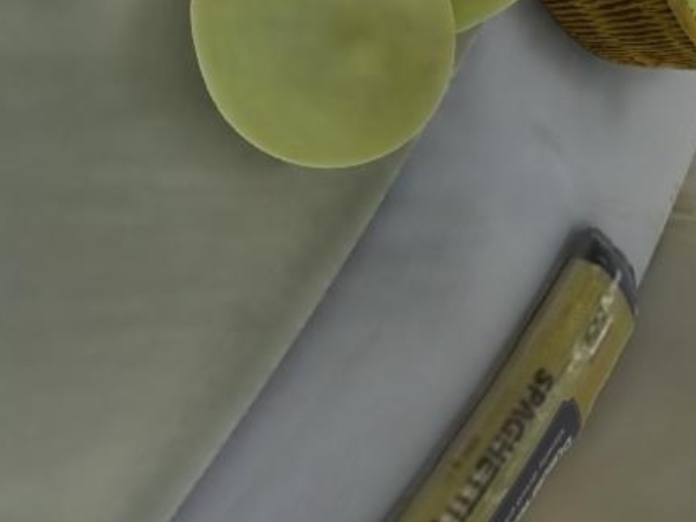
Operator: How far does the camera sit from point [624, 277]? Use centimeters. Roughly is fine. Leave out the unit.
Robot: 34
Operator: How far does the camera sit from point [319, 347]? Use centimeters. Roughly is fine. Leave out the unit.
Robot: 25
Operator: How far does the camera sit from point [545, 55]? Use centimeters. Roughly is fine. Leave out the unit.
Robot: 32
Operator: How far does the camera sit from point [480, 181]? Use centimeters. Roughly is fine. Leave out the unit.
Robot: 30
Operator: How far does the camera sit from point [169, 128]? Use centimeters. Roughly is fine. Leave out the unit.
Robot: 19
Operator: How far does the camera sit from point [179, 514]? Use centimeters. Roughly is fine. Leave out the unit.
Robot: 22
